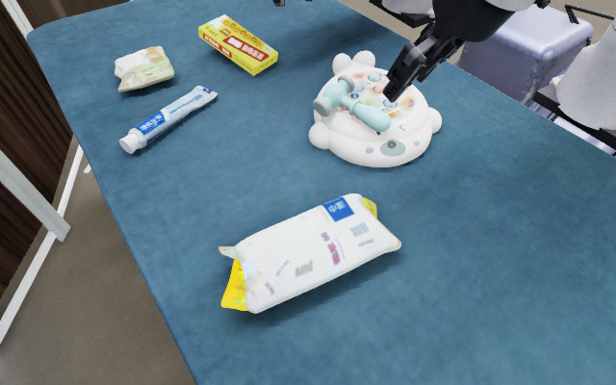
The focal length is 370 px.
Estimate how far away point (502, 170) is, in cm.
58.7
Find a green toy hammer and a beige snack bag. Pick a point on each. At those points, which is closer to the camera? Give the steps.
Green toy hammer: at (331, 93), depth ~ 58.2 cm
Beige snack bag: at (129, 72), depth ~ 71.2 cm
Compare the depths: 58.2 < 71.2
Closer to the camera: green toy hammer
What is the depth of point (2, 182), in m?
1.087
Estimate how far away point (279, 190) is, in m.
0.563
